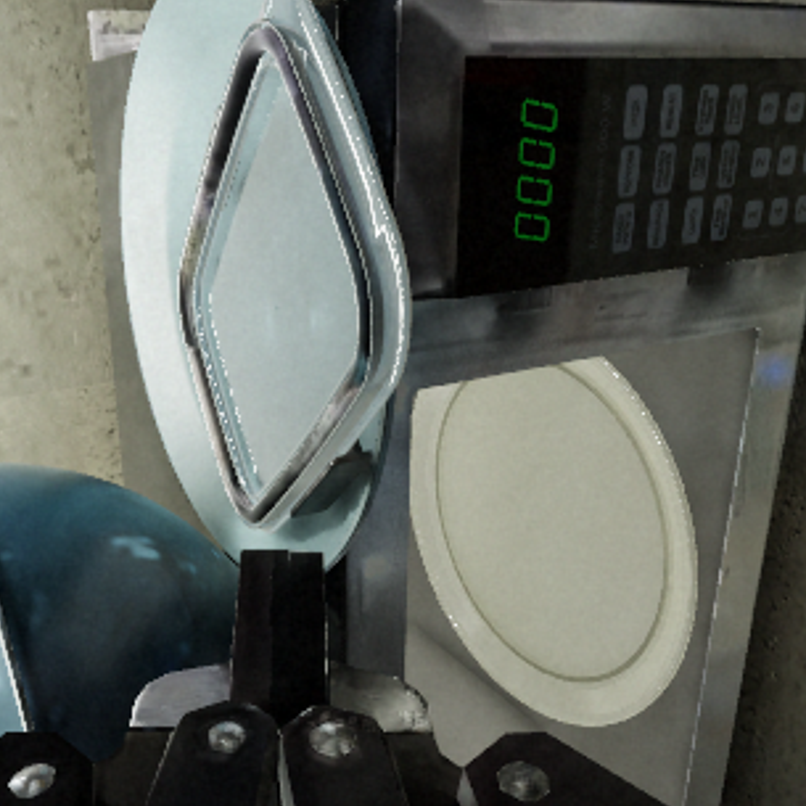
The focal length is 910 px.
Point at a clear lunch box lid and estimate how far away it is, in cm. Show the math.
Position in the image: (286, 122)
Edge pixels: (234, 58), (343, 492)
Span in the image = √((343 − 234)² + (492 − 58)²) = 447 px
Real span ≈ 13.9 cm
Distance from the camera = focal length × real span ÷ span in the image = 910 × 13.9 ÷ 447 = 28.3 cm
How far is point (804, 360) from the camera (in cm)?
47.1
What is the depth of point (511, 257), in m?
0.298
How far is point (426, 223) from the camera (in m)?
0.283
